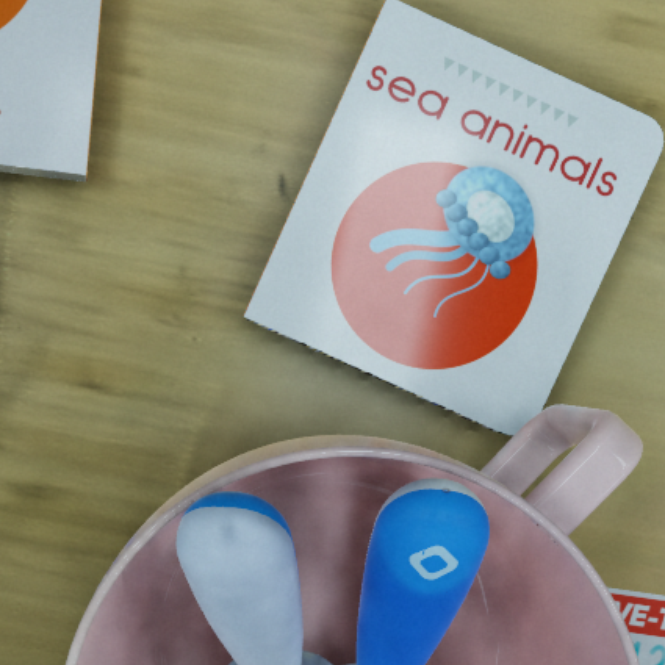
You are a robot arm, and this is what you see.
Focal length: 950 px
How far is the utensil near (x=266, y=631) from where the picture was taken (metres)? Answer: 0.200 metres
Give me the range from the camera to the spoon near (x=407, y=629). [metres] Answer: 0.209 metres
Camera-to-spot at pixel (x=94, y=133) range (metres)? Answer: 0.285 metres
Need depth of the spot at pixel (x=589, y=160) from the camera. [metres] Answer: 0.283 metres
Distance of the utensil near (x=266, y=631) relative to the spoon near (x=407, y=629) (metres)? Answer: 0.032 metres
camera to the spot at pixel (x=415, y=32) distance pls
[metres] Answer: 0.280 metres
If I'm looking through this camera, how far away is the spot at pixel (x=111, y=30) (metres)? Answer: 0.286 metres
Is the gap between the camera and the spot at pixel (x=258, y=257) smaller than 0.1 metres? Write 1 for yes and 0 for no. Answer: 0
